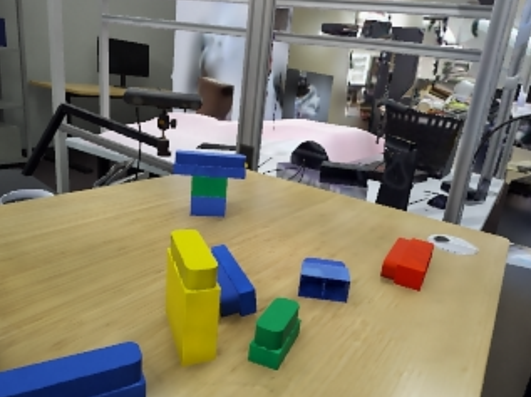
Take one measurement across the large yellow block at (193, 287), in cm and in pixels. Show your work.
True size ≈ 12.9 cm
Endpoints: (193, 229), (193, 363)
Size in the image = 363 − 229 = 134 px
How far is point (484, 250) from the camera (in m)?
0.756
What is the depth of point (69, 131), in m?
1.660
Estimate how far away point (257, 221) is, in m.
0.747
